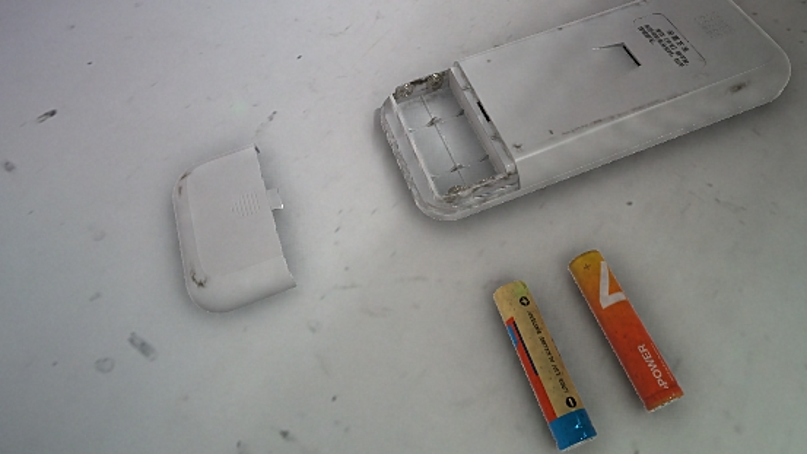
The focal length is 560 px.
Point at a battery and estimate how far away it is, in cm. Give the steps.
Pixel: (559, 412)
Edges: (505, 284), (579, 444)
Span in the image = sqrt((579 - 505)**2 + (444 - 284)**2) = 176 px
Actual span ~ 4.4 cm
Depth = focal length * actual span / span in the image = 560 * 4.4 / 176 = 14.0 cm
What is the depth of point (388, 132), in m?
0.191
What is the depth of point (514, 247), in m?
0.173
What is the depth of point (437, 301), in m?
0.166
